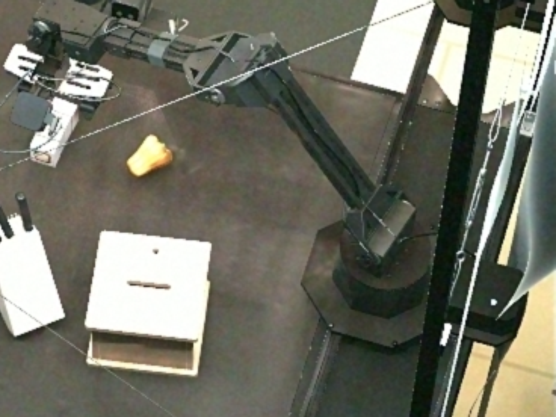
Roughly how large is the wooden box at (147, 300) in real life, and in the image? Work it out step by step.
Actual span: about 18.2 cm
Opposite edges: (139, 371), (155, 237)
Span in the image = sqrt((155 - 139)^2 + (371 - 237)^2) = 135 px
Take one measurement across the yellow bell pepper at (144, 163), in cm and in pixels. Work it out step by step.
Actual span: about 6.2 cm
Opposite edges: (133, 175), (164, 143)
Span in the image = sqrt((164 - 133)^2 + (175 - 143)^2) = 45 px
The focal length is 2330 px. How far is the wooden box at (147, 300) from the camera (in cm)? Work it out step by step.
Depth = focal length * actual span / span in the image = 2330 * 18.2 / 135 = 314.1 cm
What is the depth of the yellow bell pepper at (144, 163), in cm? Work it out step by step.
Depth = focal length * actual span / span in the image = 2330 * 6.2 / 45 = 321.0 cm
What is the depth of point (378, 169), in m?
3.303
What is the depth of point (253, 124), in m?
3.341
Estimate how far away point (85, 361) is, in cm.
314.0
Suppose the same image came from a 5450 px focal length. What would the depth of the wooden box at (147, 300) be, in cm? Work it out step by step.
Depth = focal length * actual span / span in the image = 5450 * 18.2 / 135 = 734.7 cm
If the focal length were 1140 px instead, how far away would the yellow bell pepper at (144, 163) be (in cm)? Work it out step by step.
Depth = focal length * actual span / span in the image = 1140 * 6.2 / 45 = 157.1 cm
